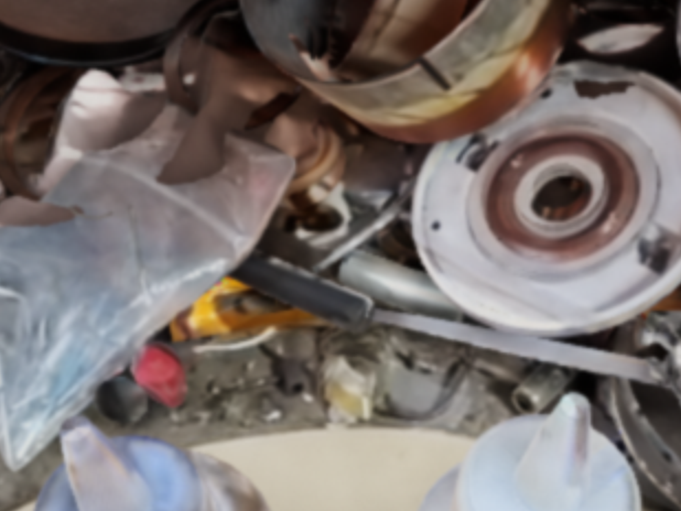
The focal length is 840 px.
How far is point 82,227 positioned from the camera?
0.317 metres

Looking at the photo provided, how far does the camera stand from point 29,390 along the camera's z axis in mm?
290

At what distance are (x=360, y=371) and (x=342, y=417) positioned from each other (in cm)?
2.0

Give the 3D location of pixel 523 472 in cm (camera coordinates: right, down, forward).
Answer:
(2.7, 3.2, 11.7)

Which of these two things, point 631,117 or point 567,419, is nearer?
point 567,419

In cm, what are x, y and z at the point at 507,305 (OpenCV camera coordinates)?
(5.6, 1.7, 27.5)

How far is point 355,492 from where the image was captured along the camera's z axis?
25.6 cm

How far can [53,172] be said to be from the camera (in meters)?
0.344

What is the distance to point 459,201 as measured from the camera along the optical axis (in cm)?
30.3

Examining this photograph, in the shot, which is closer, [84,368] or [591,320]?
[591,320]

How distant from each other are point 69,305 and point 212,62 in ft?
0.339

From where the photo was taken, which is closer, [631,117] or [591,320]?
[591,320]

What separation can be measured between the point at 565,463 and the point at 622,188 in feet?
0.612

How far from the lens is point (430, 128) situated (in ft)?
1.004

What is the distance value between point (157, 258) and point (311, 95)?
0.087m

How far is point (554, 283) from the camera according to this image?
0.272 m

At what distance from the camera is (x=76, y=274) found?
30.8 cm
